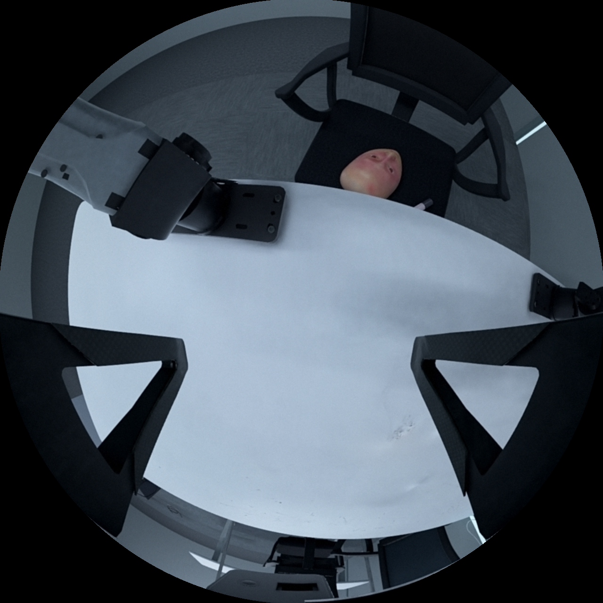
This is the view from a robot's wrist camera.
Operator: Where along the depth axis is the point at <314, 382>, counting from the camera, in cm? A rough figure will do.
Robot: approx. 25 cm
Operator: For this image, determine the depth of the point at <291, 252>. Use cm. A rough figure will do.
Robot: approx. 24 cm
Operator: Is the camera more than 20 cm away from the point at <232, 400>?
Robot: yes
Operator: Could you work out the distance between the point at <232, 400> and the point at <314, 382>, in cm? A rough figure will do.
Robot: approx. 13 cm
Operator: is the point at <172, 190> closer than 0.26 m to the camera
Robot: yes
